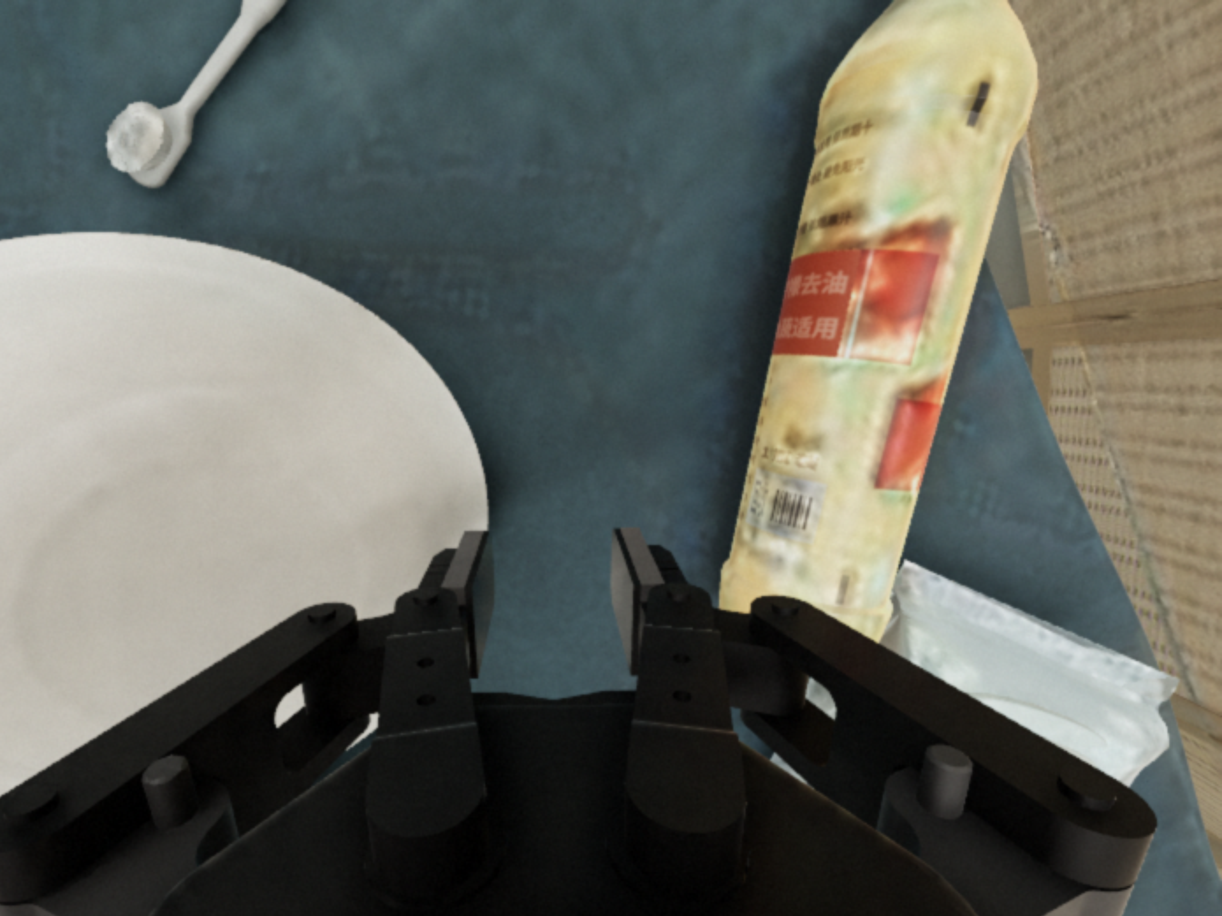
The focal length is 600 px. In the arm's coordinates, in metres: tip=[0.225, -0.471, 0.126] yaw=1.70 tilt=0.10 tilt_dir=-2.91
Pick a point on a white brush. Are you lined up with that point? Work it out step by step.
White brush: at (146, 152)
Where the gripper would land: (553, 496)
Error right in the picture ≈ -0.140 m
Error up in the picture ≈ 0.129 m
Picture right, in the arm's axes = (cos(yaw), sin(yaw)) = (cos(1.70), sin(1.70)) = (-0.129, 0.992)
Picture up, in the arm's axes = (-sin(yaw), cos(yaw)) = (-0.992, -0.129)
Move = error right × picture right + error up × picture up = -0.140 × (-0.129, 0.992) + 0.129 × (-0.992, -0.129) = (-0.110, -0.156) m
New position = tip + move = (0.225, -0.471) + (-0.110, -0.156) = (0.115, -0.627) m
Distance to move = √((-0.110)² + (-0.156)²) = 0.191 m
Lined up (within 0.02 m)? 0.191 ≥ 0.02, so no
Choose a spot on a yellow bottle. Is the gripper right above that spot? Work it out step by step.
Yellow bottle: at (913, 227)
Where the gripper would land: (553, 496)
Error right in the picture ≈ 0.105 m
Error up in the picture ≈ 0.090 m
Picture right, in the arm's axes = (cos(yaw), sin(yaw)) = (cos(1.70), sin(1.70)) = (-0.129, 0.992)
Picture up, in the arm's axes = (-sin(yaw), cos(yaw)) = (-0.992, -0.129)
Move = error right × picture right + error up × picture up = 0.105 × (-0.129, 0.992) + 0.090 × (-0.992, -0.129) = (-0.103, 0.093) m
New position = tip + move = (0.225, -0.471) + (-0.103, 0.093) = (0.122, -0.378) m
Distance to move = √((-0.103)² + 0.093²) = 0.139 m
Lined up (within 0.02 m)? 0.139 ≥ 0.02, so no
